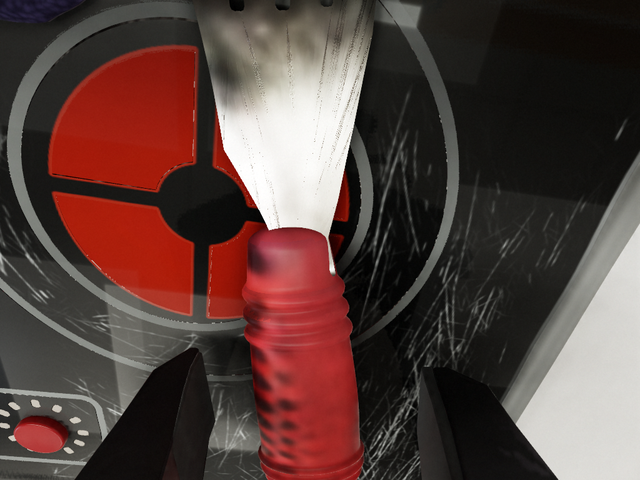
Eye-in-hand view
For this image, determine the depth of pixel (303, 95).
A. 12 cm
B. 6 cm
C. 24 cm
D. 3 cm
B

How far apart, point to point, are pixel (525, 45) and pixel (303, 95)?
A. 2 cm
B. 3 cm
B

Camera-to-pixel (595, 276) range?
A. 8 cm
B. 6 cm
A

